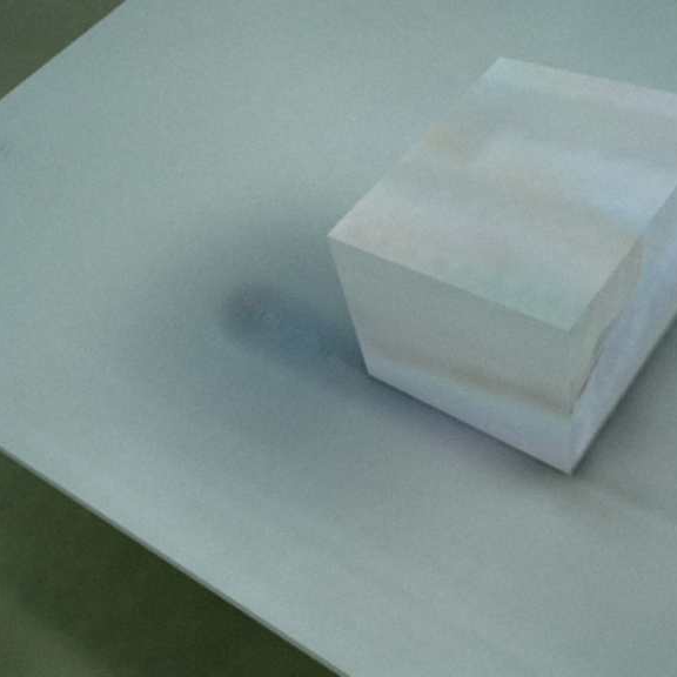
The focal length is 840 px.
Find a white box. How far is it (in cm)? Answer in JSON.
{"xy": [463, 255], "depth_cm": 62.7}
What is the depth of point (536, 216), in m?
0.64
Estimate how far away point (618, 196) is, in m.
0.63
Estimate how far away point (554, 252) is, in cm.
60.9
